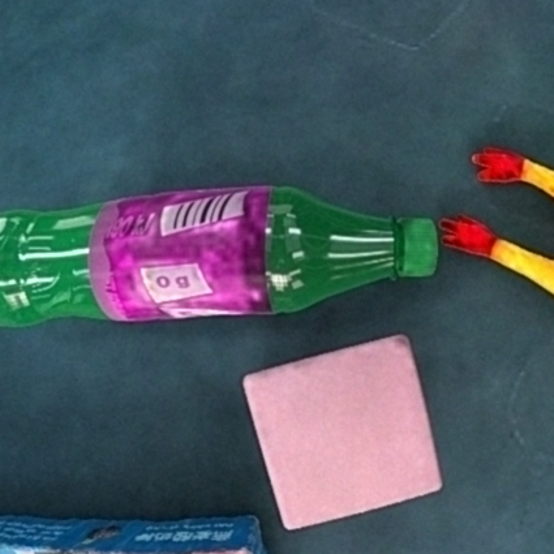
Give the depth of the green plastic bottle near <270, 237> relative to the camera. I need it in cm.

Somewhere near 19.9 cm.

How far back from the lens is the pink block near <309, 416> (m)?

About 0.182 m.

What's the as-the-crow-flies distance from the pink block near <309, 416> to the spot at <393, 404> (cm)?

Around 3.4 cm.

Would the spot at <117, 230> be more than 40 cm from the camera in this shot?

No.

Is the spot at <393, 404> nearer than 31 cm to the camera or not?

Yes.

